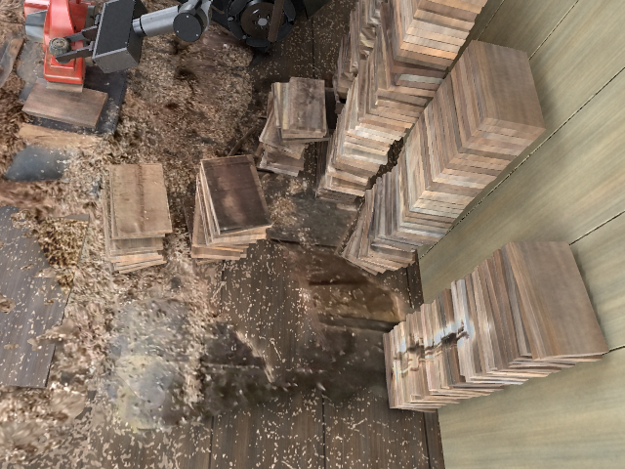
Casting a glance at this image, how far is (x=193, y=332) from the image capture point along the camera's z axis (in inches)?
37.25

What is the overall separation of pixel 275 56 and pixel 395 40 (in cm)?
63.0

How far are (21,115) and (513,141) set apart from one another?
97.5 cm

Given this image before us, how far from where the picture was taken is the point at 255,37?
1.296 m

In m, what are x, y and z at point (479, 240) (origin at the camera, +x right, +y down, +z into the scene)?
(0.306, 0.012, 0.896)

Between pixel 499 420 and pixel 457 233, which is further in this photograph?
pixel 457 233

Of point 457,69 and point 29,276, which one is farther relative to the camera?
point 29,276

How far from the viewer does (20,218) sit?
947 millimetres

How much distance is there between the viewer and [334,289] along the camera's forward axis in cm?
105.7

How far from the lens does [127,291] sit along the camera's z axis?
95.0cm

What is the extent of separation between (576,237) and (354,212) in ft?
1.853

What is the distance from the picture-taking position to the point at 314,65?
135.0 cm

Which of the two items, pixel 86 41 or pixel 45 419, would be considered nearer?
pixel 45 419

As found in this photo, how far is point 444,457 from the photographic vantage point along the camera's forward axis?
37.21 inches

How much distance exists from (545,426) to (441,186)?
38.5 centimetres

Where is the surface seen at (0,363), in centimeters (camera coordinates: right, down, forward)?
(-53.1, 22.0, 82.8)

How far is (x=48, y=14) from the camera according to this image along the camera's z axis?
1.046 meters
